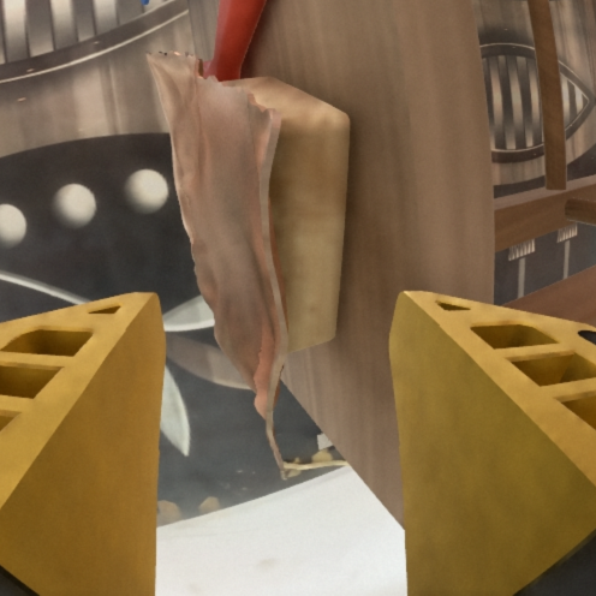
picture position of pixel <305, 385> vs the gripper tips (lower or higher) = Lower
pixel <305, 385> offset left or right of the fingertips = 0.02 meters right
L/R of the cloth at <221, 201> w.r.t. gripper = Left
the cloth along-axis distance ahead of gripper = 0.06 meters
